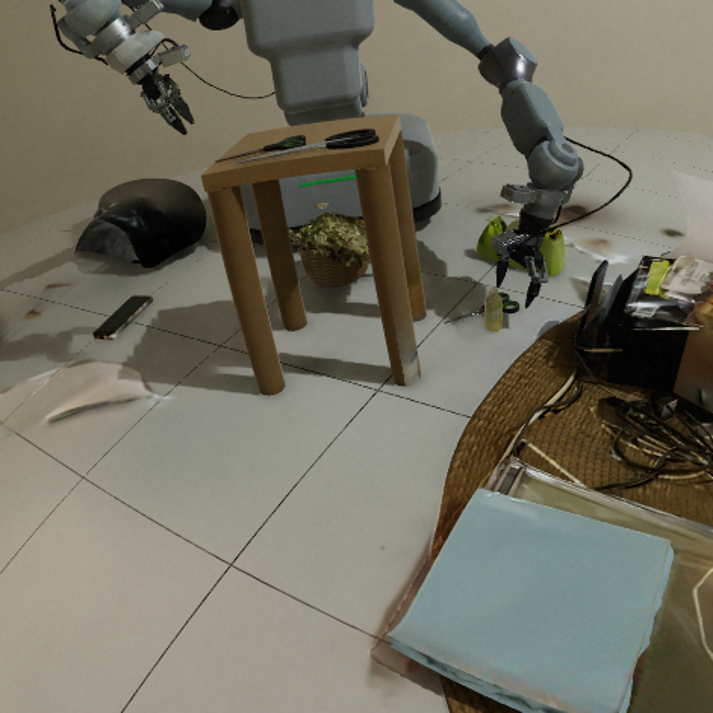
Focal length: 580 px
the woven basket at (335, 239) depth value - 52 inches.
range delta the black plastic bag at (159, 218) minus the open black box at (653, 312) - 33 inches.
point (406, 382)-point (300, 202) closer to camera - Point (406, 382).
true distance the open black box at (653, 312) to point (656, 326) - 1 inch.
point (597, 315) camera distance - 38 inches.
